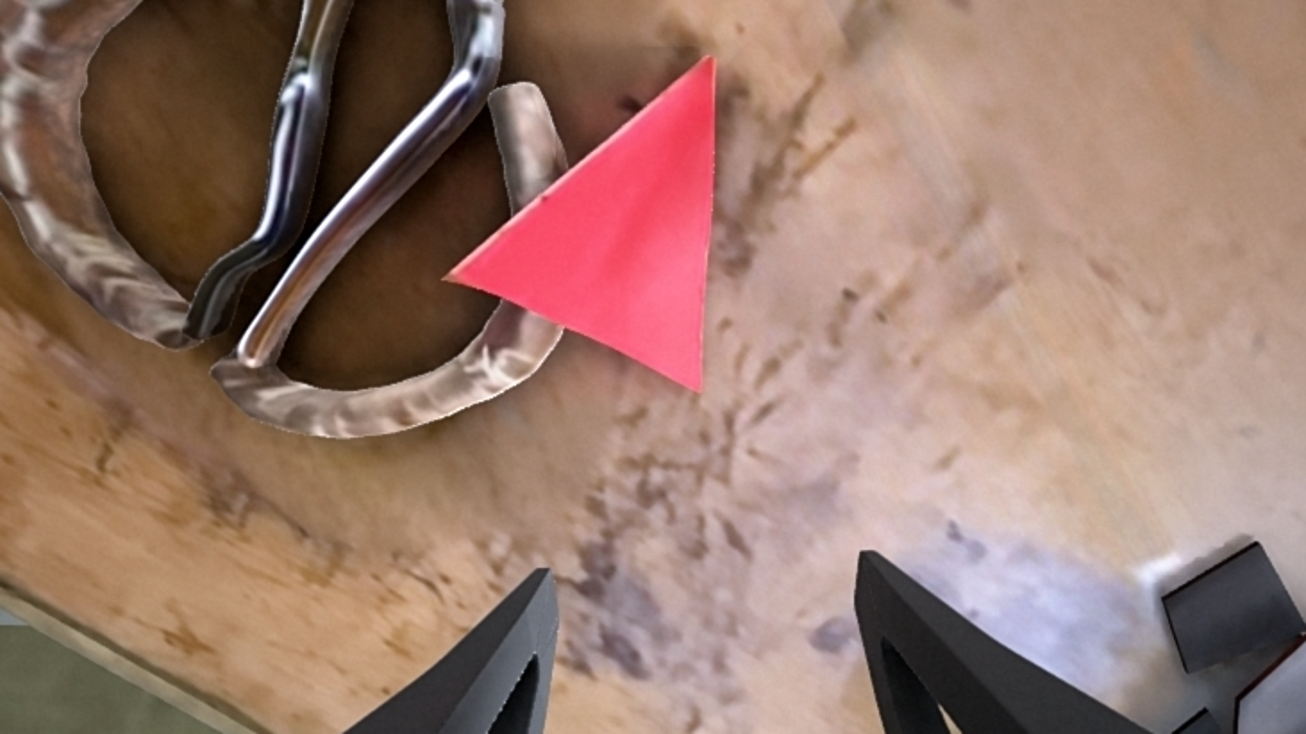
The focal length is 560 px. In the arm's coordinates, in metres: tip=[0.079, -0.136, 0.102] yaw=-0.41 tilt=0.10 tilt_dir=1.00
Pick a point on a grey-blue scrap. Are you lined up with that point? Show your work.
Grey-blue scrap: at (1287, 697)
Spot straight below the gripper: (694, 458)
Gap right in the picture ≈ 0.189 m
Gap up in the picture ≈ -0.090 m
Picture right, in the arm's axes = (cos(yaw), sin(yaw)) = (cos(-0.41), sin(-0.41)) = (0.917, -0.399)
Picture up, in the arm's axes = (-sin(yaw), cos(yaw)) = (0.399, 0.917)
Move = gap right × picture right + gap up × picture up = 0.189 × (0.917, -0.399) + (-0.090) × (0.399, 0.917) = (0.137, -0.158) m
Goal = tip + move = (0.079, -0.136) + (0.137, -0.158) = (0.216, -0.294) m
Distance to move = √(0.137² + (-0.158)²) = 0.209 m
Lined up (within 0.02 m)? 0.209 ≥ 0.02, so no
